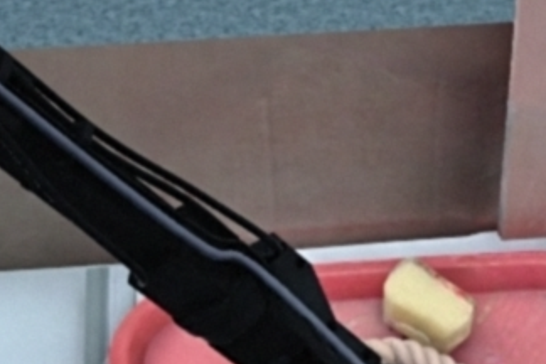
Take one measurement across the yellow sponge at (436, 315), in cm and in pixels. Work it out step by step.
Actual span ~ 5.7 cm
Edges: (386, 280), (466, 336)
Span in pixels = sqrt((466 - 386)**2 + (336 - 280)**2) = 98 px
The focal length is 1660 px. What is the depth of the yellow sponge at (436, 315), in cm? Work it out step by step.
Distance from the camera = focal length * actual span / span in pixels = 1660 * 5.7 / 98 = 96.6 cm
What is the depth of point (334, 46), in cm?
92.1
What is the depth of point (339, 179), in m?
1.002
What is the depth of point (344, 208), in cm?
102.1
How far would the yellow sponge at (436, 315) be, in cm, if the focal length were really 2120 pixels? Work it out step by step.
Distance from the camera = focal length * actual span / span in pixels = 2120 * 5.7 / 98 = 123.3 cm
